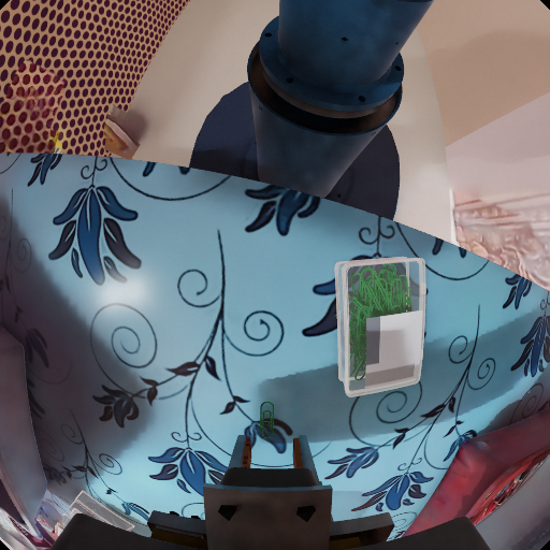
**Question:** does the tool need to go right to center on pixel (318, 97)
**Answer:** Yes.

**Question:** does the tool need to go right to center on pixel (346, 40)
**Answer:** Yes.

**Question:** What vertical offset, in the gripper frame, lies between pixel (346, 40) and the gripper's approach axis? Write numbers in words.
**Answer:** Twenty-four centimetres up.

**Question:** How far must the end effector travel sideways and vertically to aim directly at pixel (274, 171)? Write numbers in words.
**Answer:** Zero centimetres to the right, twenty-three centimetres up.

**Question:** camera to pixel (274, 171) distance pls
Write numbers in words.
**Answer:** Thirty-nine centimetres.

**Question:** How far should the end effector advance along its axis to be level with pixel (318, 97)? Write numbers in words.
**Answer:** Seven centimetres.

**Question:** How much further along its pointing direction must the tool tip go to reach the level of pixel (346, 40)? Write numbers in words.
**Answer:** One centimetre.

